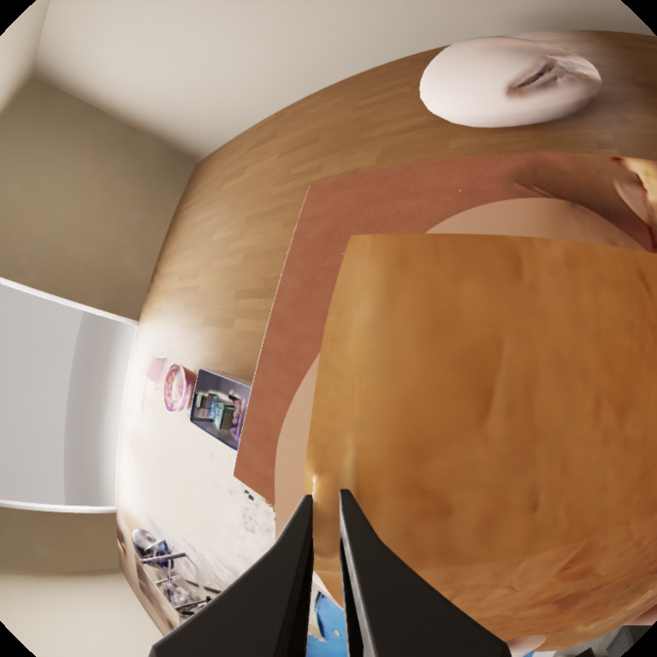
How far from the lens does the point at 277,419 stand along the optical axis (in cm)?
54.5

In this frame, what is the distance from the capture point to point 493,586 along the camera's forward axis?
10.5cm

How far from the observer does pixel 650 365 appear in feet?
0.285

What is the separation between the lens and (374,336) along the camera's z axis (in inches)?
4.51

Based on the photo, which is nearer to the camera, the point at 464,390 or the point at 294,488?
the point at 464,390

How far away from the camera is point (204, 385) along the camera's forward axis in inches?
72.06

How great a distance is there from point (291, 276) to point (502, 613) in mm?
625

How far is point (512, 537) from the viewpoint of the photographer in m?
0.091

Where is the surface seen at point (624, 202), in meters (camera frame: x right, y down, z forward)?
(0.430, -0.183, 0.262)

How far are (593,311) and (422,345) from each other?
0.084 m

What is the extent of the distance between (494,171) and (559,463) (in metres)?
0.476

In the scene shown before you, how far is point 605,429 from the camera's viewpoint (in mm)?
89

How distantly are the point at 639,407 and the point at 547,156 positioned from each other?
462mm

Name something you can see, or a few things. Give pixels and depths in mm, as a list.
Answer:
- small box [225, 414]: 1658 mm

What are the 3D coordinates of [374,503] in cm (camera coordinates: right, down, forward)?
(1.7, 6.6, 10.0)

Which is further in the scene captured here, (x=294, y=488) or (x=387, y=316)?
(x=294, y=488)

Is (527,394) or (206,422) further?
(206,422)

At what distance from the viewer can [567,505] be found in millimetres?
88
